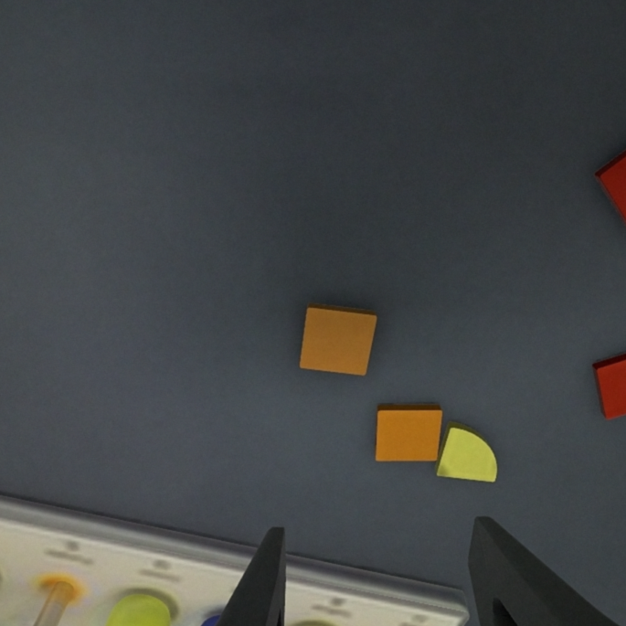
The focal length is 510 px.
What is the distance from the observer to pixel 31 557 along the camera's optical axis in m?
0.218

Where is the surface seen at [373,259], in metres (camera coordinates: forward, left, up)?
(0.173, -0.021, 0.018)

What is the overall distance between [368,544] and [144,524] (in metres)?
0.102

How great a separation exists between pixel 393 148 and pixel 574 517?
0.179 meters

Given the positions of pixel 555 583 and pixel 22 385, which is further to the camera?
pixel 22 385

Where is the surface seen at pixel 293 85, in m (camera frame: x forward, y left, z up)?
(0.151, 0.006, 0.067)

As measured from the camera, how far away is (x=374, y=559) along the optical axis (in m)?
0.234

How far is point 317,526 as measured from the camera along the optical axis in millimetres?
226

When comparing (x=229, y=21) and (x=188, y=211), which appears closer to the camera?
(x=229, y=21)

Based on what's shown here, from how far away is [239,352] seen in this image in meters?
0.189

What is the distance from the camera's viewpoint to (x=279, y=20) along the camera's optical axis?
0.144 metres

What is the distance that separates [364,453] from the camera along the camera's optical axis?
0.682 feet

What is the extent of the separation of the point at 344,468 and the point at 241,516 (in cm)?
5.3

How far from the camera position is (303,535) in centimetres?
22.8

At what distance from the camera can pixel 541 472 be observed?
0.211 meters

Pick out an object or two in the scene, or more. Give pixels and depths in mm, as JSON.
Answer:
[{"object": "yellow bead", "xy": [127, 618], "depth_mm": 214}]

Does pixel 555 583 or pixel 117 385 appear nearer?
pixel 555 583

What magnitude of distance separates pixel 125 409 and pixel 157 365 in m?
0.026
